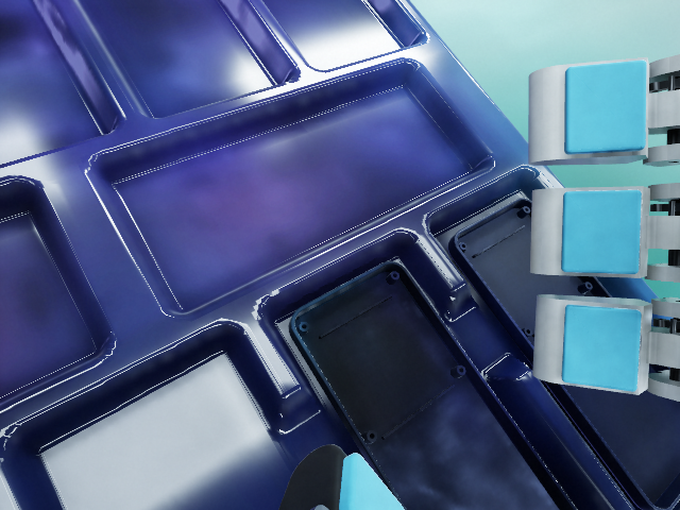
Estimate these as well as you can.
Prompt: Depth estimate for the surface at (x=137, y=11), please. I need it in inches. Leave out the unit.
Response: 8.6

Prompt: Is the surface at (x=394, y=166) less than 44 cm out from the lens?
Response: yes

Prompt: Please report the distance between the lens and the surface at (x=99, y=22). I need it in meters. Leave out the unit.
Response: 0.210

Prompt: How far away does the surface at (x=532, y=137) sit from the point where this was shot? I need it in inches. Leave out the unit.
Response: 5.1

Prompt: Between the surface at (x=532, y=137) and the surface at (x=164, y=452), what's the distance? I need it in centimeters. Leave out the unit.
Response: 14.1

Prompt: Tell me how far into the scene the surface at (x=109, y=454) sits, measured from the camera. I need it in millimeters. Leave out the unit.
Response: 140

